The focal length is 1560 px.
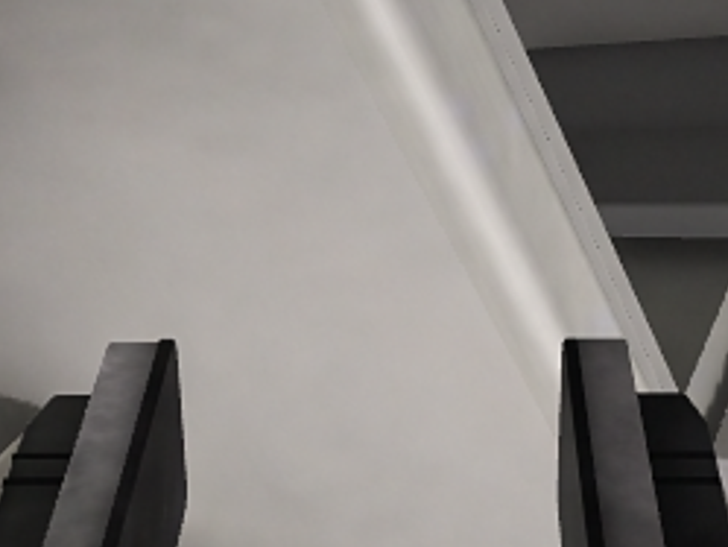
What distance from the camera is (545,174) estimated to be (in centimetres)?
32.5

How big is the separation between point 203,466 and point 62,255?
8.6cm

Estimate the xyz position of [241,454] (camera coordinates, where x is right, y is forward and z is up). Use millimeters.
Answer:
(-34, 433, -50)

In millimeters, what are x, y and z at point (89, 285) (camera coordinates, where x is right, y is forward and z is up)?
(-70, 399, -3)

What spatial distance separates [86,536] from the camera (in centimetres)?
13.1

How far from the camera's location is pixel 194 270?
0.37 metres

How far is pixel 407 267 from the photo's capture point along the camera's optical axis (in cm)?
33.2

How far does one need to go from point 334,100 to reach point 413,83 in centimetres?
1.8

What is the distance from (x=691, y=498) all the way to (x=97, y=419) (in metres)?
0.06

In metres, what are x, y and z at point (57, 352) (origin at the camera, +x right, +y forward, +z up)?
(-0.085, 0.436, -0.022)

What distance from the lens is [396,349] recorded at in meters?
0.36

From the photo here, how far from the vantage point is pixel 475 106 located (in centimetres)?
30.3

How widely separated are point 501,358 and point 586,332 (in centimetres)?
2.0

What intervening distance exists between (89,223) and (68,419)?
0.23 m

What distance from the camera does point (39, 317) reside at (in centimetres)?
42.5

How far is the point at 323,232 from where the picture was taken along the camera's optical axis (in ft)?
1.10

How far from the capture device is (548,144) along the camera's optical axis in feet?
1.20
